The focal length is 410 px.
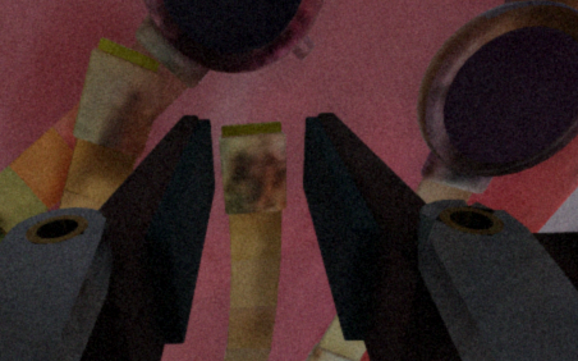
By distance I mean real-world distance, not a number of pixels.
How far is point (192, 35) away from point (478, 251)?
0.07 meters

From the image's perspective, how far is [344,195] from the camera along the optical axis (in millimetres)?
62

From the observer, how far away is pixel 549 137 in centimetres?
10.2

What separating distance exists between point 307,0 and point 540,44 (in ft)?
0.16

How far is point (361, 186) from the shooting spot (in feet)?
0.21

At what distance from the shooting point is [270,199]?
0.11m

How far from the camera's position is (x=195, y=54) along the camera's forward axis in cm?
9.1

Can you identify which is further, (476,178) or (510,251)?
(476,178)

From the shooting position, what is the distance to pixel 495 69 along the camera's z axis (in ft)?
0.31

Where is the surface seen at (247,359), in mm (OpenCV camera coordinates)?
(-15, 62, 134)

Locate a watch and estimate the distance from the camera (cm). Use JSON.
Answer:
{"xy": [255, 158], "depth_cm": 10.5}

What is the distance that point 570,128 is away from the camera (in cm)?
10.2

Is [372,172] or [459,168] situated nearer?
[372,172]

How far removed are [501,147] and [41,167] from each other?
11.7 centimetres

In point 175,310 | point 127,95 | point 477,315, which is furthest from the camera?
point 127,95

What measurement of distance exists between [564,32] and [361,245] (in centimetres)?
7.3

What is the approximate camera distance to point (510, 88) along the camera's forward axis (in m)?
0.10

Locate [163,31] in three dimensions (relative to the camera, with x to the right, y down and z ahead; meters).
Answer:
(-0.027, -0.031, 0.089)
